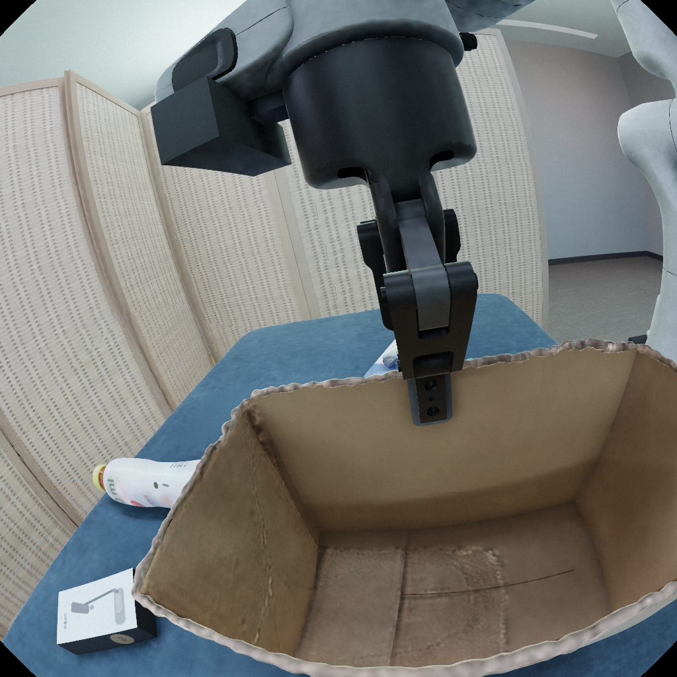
1. what depth is pixel (x=397, y=600) at
Use centimeters.
16.0 centimeters, roughly.
2. Could you tell me how far apart pixel (x=539, y=474) and pixel (x=162, y=540) really are? Use centimeters.
Approximately 22.5 centimeters.
3. Of pixel (x=484, y=174) and pixel (x=53, y=507), is the latter farther from the camera? Yes or no?
no
4. Could you estimate how far pixel (x=539, y=474) is from the camera? Use centimeters.
I'd estimate 17.4 centimeters.
5. I want to know how far pixel (x=162, y=540) is from the camera. Use centimeters.
It's roughly 8.7 centimeters from the lens.
6. Does pixel (x=186, y=523) lie farther from the camera than pixel (x=513, y=111)? Yes or no?
no
